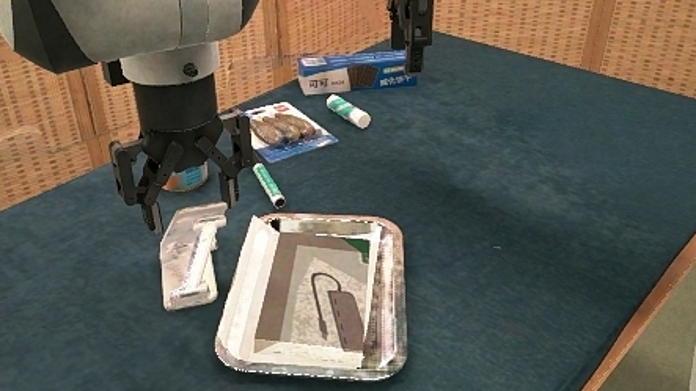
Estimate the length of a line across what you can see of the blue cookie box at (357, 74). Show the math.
Physical span ≈ 7.1 cm
Edge pixels: (355, 53), (359, 90)
Apparent span = √((359 − 355)² + (90 − 53)²) = 37 px
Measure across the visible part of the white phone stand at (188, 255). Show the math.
Physical span ≈ 6.0 cm
Edge pixels: (160, 252), (211, 259)
Apparent span = √((211 − 160)² + (259 − 252)²) = 51 px
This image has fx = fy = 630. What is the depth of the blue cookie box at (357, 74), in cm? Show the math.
Distance = focal length × physical span / apparent span = 630 × 7.1 / 37 = 120.9 cm
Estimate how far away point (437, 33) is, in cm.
141.3
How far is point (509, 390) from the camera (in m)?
0.58
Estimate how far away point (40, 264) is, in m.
0.76
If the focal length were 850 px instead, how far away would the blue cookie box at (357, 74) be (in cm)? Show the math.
Distance = focal length × physical span / apparent span = 850 × 7.1 / 37 = 163.1 cm
